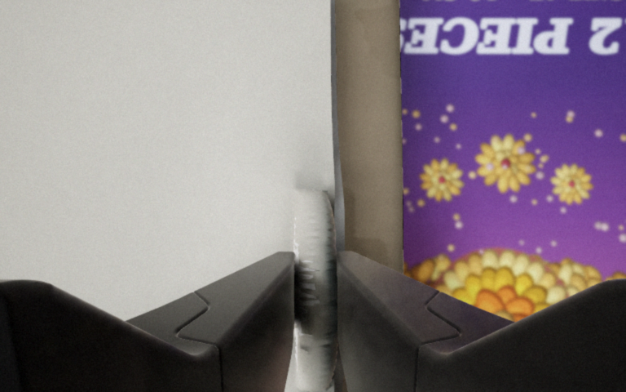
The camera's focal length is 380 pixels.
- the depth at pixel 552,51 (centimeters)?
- Pixel 552,51 appears at a camera distance of 13.5cm.
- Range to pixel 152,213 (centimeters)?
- The distance between the camera and pixel 152,213 comes out to 11.2cm.
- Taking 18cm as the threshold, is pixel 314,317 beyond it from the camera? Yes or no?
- No.
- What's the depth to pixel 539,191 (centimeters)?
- Looking through the camera, pixel 539,191 is about 13.0cm away.
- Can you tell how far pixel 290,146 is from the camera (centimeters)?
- The camera is separated from pixel 290,146 by 10.1cm.
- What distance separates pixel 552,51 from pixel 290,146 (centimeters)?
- The estimated distance from pixel 290,146 to pixel 552,51 is 10.5cm.
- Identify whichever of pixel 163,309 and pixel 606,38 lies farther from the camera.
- Of the pair pixel 163,309 and pixel 606,38, the one farther out is pixel 606,38.
